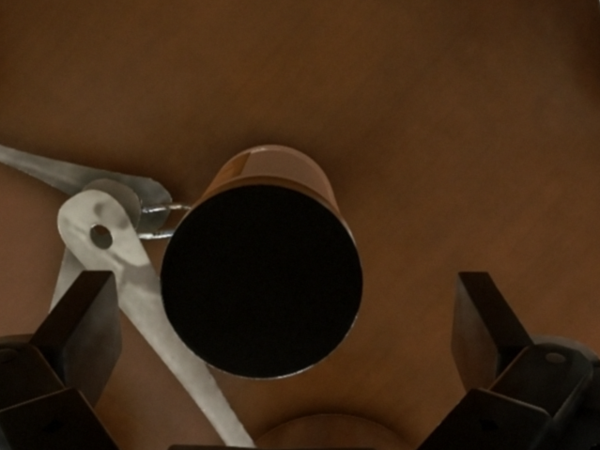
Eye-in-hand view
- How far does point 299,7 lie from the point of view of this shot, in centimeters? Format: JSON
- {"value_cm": 22.5}
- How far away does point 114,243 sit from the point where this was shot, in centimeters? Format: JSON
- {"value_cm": 19.8}
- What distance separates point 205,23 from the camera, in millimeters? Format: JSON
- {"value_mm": 225}
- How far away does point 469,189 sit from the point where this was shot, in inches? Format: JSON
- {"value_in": 9.4}
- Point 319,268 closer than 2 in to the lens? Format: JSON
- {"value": false}
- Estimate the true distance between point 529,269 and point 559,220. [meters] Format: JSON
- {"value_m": 0.020}
